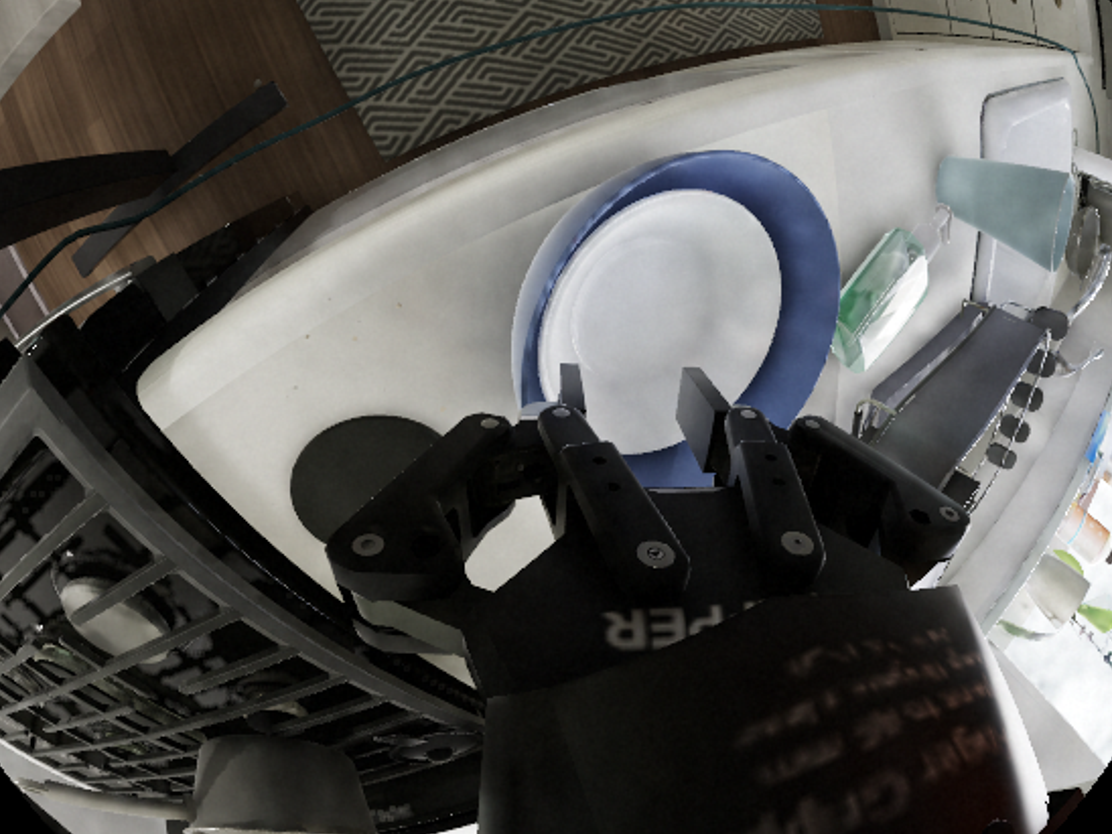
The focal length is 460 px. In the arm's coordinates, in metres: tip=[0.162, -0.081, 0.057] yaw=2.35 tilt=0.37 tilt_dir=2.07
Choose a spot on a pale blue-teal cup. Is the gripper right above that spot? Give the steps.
Pale blue-teal cup: pixel (1029, 193)
Going straight down, the gripper lands at: (565, 327)
Offset right in the picture ~ 0.354 m
Offset up in the picture ~ 0.122 m
Picture right, in the arm's axes = (cos(yaw), sin(yaw)) = (cos(2.35), sin(2.35)) = (-0.703, 0.711)
Picture up, in the arm's axes = (-sin(yaw), cos(yaw)) = (-0.711, -0.703)
Move = offset right * picture right + offset up * picture up = 0.354 * (-0.703, 0.711) + 0.122 * (-0.711, -0.703) = (-0.336, 0.166) m
Goal = tip + move = (0.162, -0.081) + (-0.336, 0.166) = (-0.174, 0.085) m
Length of the move = sqrt((-0.336)**2 + 0.166**2) = 0.375 m
Lined up (within 0.02 m)? 0.375 >= 0.02, so no
